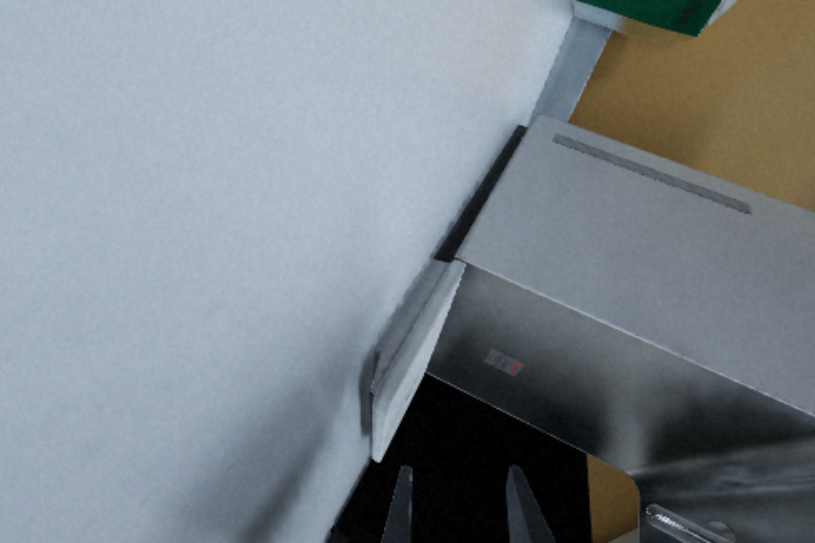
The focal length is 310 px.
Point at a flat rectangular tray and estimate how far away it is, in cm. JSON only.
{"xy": [401, 340], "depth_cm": 15.9}
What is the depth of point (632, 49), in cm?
39.4
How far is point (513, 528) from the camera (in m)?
0.092
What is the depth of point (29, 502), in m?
0.035
